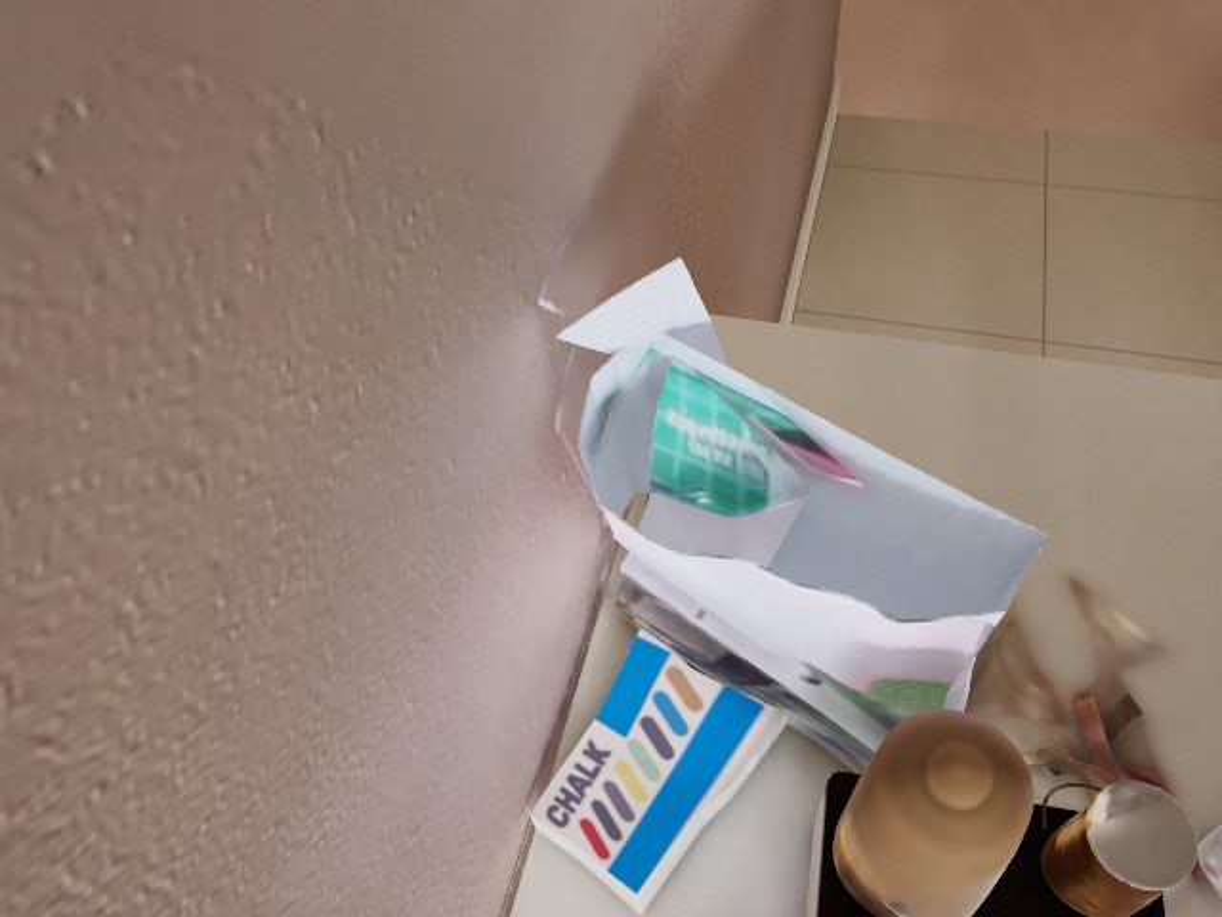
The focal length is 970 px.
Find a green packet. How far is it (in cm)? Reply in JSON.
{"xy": [730, 465], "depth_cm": 44.5}
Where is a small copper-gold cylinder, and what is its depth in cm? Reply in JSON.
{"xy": [1125, 864], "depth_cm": 39.6}
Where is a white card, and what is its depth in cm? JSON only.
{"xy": [661, 306], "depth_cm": 44.6}
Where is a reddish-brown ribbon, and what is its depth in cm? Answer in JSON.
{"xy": [1100, 772], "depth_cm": 52.5}
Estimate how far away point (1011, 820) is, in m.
0.359
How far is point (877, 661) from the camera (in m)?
0.438
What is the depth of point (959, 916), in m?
0.412
